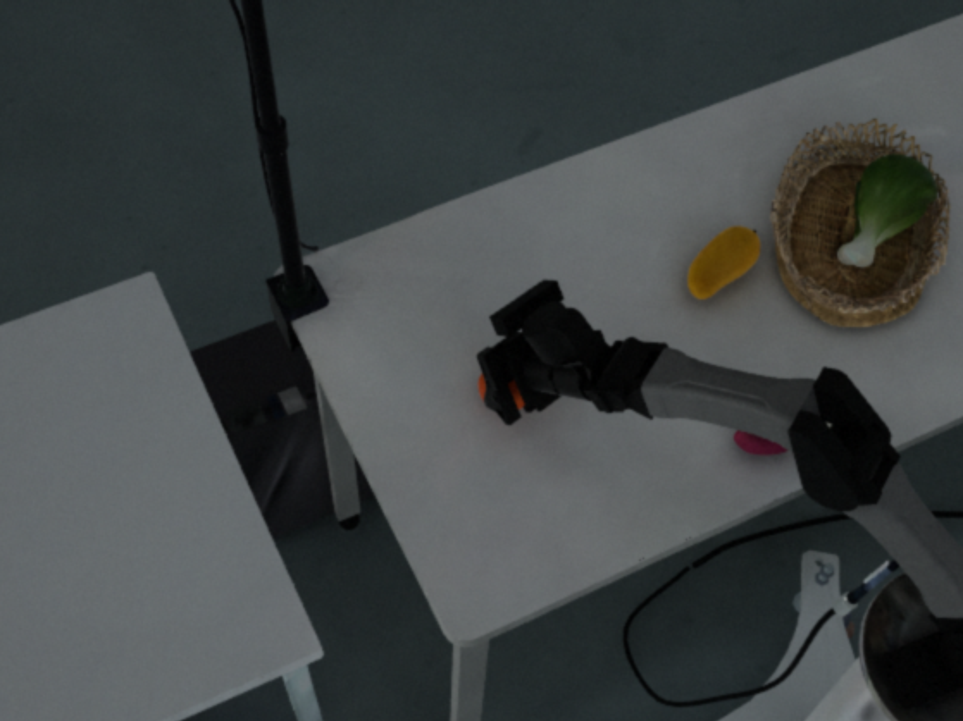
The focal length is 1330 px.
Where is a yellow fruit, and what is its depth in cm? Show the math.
Location: (710, 277)
Edges: (687, 286), (755, 235)
Span in the image = √((755 − 687)² + (286 − 235)²) = 85 px
Physical span ≈ 11.9 cm
Depth = focal length × physical span ÷ span in the image = 1330 × 11.9 ÷ 85 = 186.2 cm
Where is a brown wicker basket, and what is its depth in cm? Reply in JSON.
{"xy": [813, 195], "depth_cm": 190.1}
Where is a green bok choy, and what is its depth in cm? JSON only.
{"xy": [888, 198], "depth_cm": 182.5}
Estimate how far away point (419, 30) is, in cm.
307.7
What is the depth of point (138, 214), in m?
2.794
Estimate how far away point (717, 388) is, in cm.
140.1
